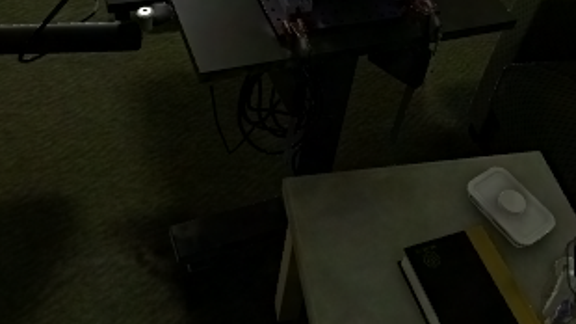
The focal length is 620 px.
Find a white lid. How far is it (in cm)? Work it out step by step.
Pixel: (500, 189)
Edge pixels: (478, 175), (540, 237)
Apparent span = sqrt((540 - 478)^2 + (237 - 175)^2) = 88 px
Actual span ≈ 16.0 cm
Depth = focal length * actual span / apparent span = 620 * 16.0 / 88 = 112.7 cm
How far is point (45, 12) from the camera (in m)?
1.970
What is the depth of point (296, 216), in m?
1.097
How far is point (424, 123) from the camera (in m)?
1.948
